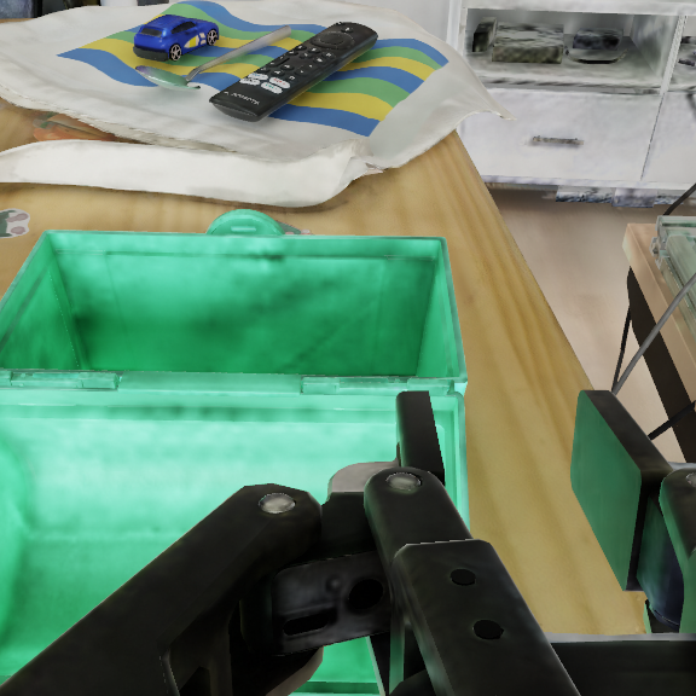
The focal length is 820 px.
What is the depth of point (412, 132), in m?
0.483
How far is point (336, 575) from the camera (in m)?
0.114
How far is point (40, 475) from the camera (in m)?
0.238
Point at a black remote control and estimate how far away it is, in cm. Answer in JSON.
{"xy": [303, 74], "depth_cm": 51.6}
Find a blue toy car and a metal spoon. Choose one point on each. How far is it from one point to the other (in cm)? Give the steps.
Blue toy car: at (174, 42), depth ≈ 56.2 cm
Metal spoon: at (155, 74), depth ≈ 52.0 cm
Gap in the image plane ≈ 3.6 cm
Depth gap = 56.2 - 52.0 = 4.2 cm
Total distance = sqrt(gap in the image plane^2 + depth gap^2) = sqrt(3.6^2 + 4.2^2) = 5.5 cm
